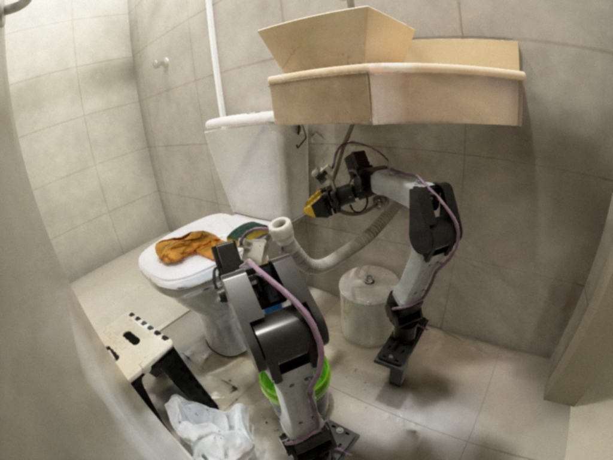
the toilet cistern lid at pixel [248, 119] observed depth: 36.2 inches
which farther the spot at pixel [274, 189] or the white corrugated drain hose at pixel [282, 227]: the spot at pixel [274, 189]
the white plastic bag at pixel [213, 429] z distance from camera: 24.1 inches
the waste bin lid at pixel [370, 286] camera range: 38.9 inches
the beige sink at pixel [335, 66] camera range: 21.3 inches
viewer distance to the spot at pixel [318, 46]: 21.7 inches
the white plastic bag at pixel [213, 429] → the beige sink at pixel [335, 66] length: 33.7 inches
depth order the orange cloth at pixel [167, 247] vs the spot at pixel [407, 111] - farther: the orange cloth at pixel [167, 247]
